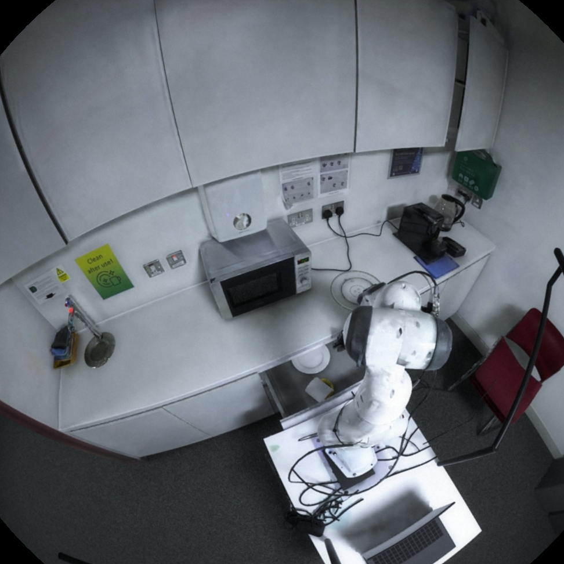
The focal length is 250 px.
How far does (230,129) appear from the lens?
24.97 inches

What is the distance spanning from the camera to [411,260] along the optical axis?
4.362ft

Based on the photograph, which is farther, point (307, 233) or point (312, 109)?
point (307, 233)

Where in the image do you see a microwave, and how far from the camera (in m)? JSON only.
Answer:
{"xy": [244, 281], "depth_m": 1.021}

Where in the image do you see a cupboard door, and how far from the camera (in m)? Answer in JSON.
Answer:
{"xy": [483, 101], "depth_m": 0.784}

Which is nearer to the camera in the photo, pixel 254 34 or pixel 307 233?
pixel 254 34

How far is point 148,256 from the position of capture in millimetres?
1086

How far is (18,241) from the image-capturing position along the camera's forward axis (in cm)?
48.8

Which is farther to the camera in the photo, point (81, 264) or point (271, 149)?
point (81, 264)

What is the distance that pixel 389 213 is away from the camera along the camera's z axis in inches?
61.92

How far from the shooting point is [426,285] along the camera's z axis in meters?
1.194

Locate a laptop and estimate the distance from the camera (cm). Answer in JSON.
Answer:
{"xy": [420, 540], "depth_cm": 48.5}

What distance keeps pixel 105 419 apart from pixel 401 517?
1.286 meters

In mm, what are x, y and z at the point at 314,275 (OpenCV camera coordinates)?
(169, -35, 1304)

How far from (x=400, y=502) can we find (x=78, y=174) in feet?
5.072

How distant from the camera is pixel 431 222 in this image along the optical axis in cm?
117.7

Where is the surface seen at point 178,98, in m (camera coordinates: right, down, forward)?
(-0.277, -0.487, 0.514)

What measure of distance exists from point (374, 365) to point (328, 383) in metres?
0.736

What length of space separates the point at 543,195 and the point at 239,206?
5.830ft

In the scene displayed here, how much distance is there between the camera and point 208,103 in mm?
557

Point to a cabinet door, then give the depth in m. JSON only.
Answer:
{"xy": [96, 84], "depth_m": 0.380}
